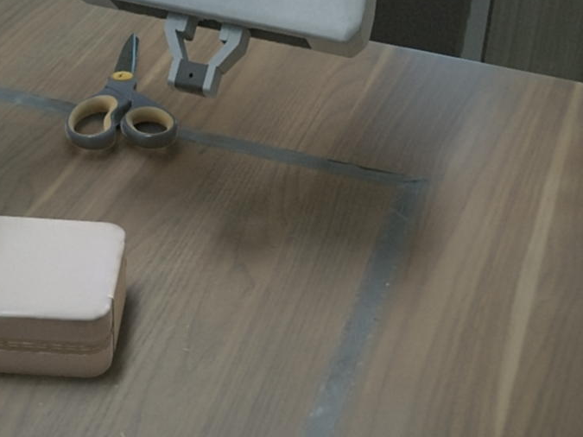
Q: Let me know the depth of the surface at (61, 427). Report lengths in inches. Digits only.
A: 29.0
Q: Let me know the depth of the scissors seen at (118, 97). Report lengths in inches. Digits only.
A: 40.1
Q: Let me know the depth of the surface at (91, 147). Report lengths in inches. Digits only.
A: 38.1
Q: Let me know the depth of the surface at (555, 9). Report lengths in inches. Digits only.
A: 93.5
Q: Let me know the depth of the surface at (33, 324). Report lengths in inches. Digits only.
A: 29.5
